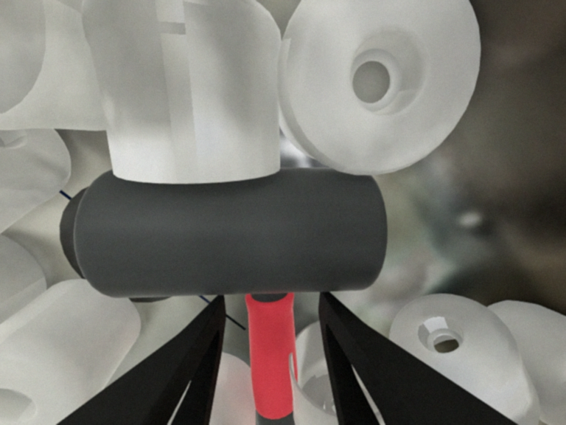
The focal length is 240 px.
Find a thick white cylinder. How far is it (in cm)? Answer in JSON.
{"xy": [392, 31], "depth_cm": 6.2}
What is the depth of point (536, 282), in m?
0.133
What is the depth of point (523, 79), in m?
0.065
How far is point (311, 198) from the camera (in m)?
0.079
